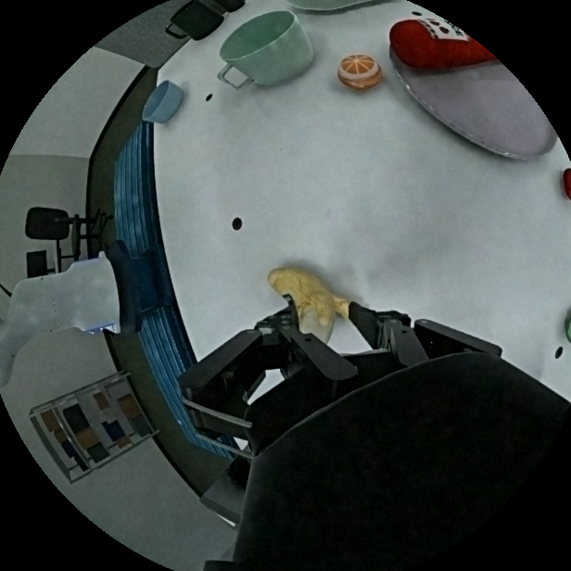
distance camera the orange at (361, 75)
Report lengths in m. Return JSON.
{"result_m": 0.152}
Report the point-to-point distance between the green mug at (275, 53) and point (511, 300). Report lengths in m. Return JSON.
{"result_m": 0.427}
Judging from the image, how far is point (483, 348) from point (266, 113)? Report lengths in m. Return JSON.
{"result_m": 0.365}
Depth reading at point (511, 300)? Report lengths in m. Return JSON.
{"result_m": 0.149}
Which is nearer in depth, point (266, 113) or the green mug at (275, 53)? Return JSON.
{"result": "green mug at (275, 53)"}
